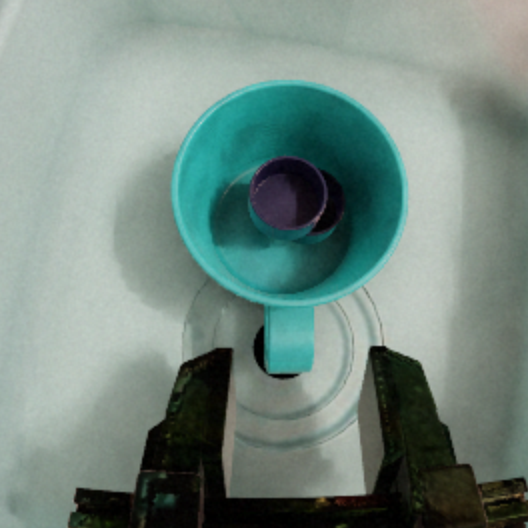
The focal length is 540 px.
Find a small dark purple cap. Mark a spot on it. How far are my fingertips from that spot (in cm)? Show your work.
Where the fingertips would meet: at (297, 381), depth ≈ 13.8 cm
Small dark purple cap: at (291, 183), depth ≈ 16.3 cm
Forward = object depth − fingertip depth = 16.3 − 13.8 = 2.5 cm
Right of the fingertips ≈ -0.1 cm
Down from the fingertips ≈ -5.4 cm
Straight-line distance = √(forward² + right² + down²) = √(2.5² + (-0.1)² + (-5.4)²) = 6.0 cm
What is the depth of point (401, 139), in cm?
19.1
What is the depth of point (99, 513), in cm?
10.0
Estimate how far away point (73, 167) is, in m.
0.185
